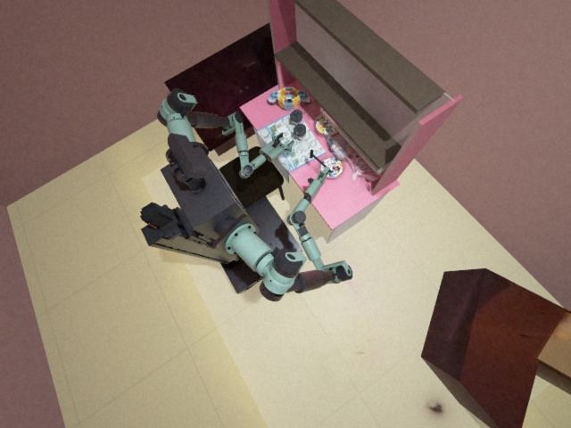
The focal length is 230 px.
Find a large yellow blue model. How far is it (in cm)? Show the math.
Location: (290, 104)
Edges: (268, 98), (309, 98)
Span in the image = 309 − 268 = 41 px
True span ≈ 27.3 cm
Depth = focal length × true span / span in the image = 230 × 27.3 / 41 = 153.1 cm
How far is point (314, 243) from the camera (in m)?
1.044
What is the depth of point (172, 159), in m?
0.674
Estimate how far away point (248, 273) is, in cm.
169.9
